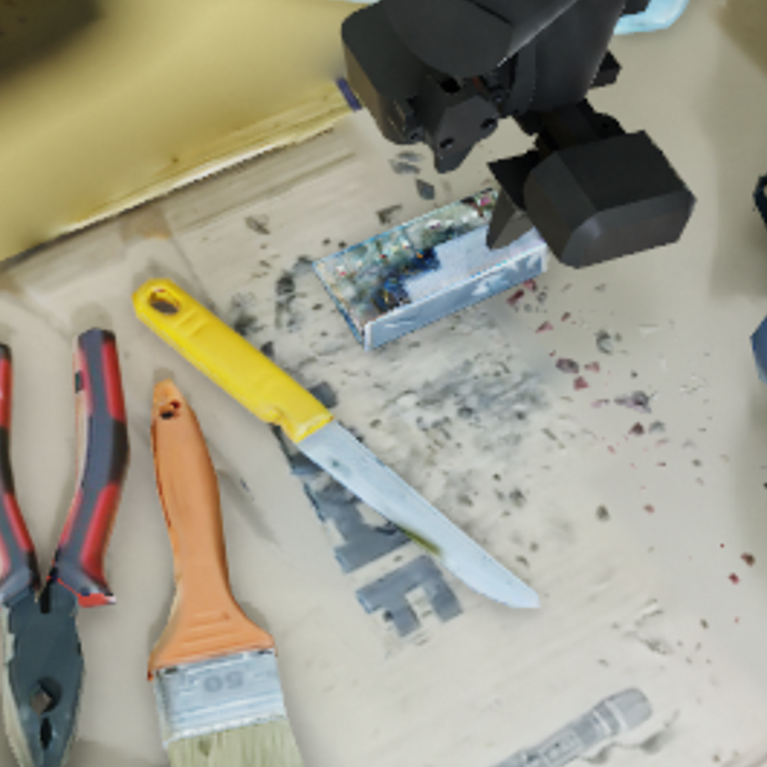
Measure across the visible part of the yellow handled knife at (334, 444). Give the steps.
True size ≈ 23.8 cm
Endpoints: (138, 287), (536, 607)
Apparent size = √((536 - 138)² + (607 - 287)²) = 511 px
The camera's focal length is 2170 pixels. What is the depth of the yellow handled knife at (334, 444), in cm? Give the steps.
Depth = focal length × true size / apparent size = 2170 × 23.8 / 511 = 101.1 cm
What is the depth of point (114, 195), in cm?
103.7
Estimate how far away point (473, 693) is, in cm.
90.7
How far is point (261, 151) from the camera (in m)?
1.055
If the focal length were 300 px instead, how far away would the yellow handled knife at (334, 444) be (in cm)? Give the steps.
Depth = focal length × true size / apparent size = 300 × 23.8 / 511 = 14.0 cm
